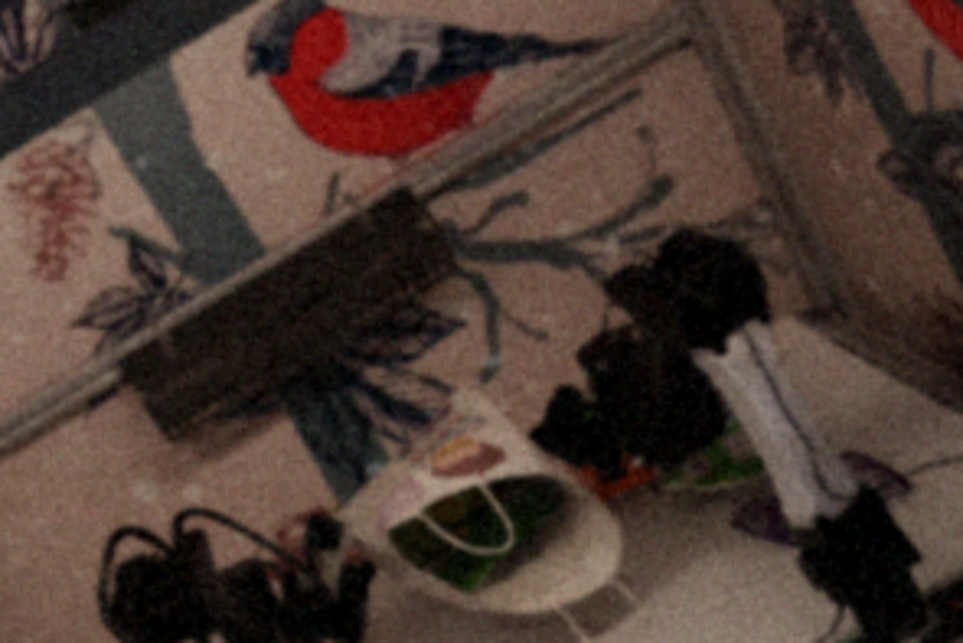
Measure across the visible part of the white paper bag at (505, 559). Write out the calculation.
Real size ≈ 18.5 cm
Edges: (463, 606), (577, 481)
Size in pixels = sqrt((577 - 463)^2 + (606 - 481)^2) = 169 px
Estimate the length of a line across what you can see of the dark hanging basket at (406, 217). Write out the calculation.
Real size ≈ 40.6 cm
Edges: (137, 394), (430, 215)
Size in pixels = sqrt((430 - 137)^2 + (394 - 215)^2) = 343 px
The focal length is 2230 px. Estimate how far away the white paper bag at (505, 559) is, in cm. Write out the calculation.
Depth = focal length * real size / size in pixels = 2230 * 18.5 / 169 = 244.1 cm
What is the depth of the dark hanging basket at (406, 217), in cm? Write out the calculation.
Depth = focal length * real size / size in pixels = 2230 * 40.6 / 343 = 264.0 cm
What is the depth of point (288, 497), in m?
2.799
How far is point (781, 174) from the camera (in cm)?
270.5
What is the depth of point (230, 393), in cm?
257.1
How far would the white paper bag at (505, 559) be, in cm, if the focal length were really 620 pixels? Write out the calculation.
Depth = focal length * real size / size in pixels = 620 * 18.5 / 169 = 67.9 cm
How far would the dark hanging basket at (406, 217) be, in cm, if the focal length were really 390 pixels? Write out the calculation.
Depth = focal length * real size / size in pixels = 390 * 40.6 / 343 = 46.2 cm
